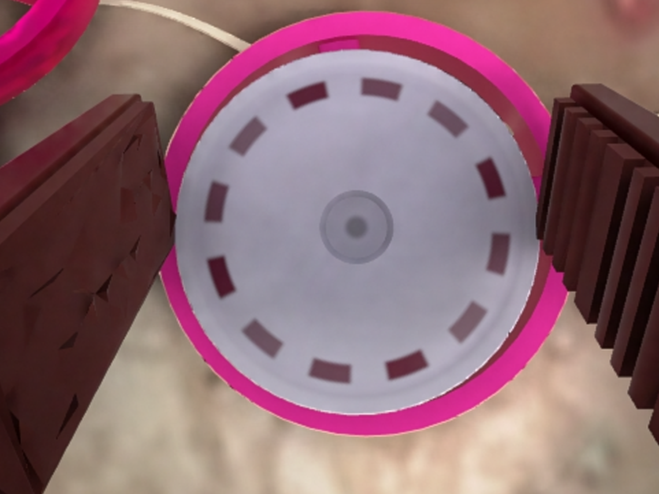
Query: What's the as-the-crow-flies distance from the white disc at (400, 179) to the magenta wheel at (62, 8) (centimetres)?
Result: 5.6 centimeters
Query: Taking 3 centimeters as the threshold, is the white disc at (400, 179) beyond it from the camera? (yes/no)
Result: yes
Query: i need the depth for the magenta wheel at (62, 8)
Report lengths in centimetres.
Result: 8.0 centimeters
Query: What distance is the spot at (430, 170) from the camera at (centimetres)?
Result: 7.6 centimeters
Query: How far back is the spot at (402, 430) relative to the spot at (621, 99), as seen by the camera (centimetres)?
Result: 2.0 centimeters
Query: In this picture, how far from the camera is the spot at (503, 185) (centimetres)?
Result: 7.8 centimeters
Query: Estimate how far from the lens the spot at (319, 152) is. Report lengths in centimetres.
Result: 7.6 centimeters
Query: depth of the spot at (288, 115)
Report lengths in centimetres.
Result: 7.8 centimeters
